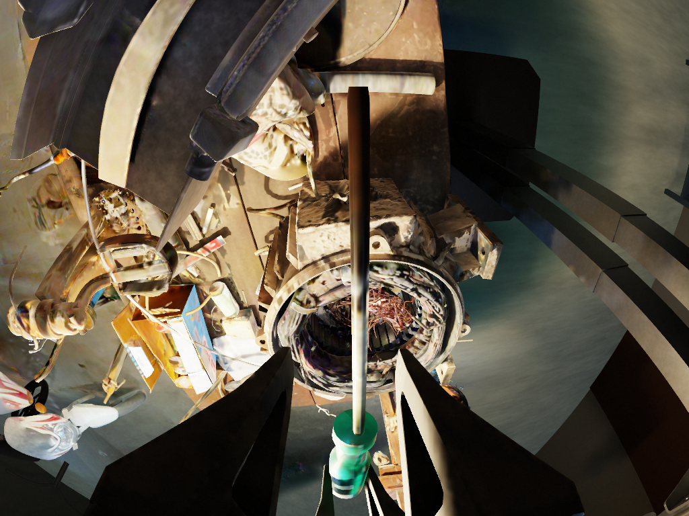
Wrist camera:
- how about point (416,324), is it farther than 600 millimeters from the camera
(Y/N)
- N
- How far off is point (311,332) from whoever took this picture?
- 438 millimeters
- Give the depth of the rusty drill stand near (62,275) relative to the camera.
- 280 millimeters
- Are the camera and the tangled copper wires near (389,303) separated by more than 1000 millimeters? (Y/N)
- N
